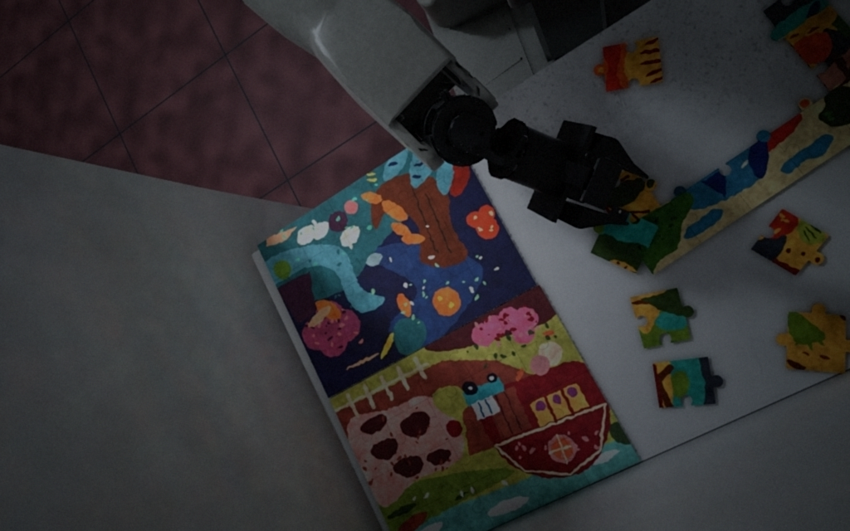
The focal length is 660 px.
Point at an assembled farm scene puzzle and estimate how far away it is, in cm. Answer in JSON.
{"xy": [486, 432], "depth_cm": 78.8}
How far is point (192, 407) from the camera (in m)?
0.66
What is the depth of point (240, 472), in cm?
67.3
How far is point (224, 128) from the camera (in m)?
1.78
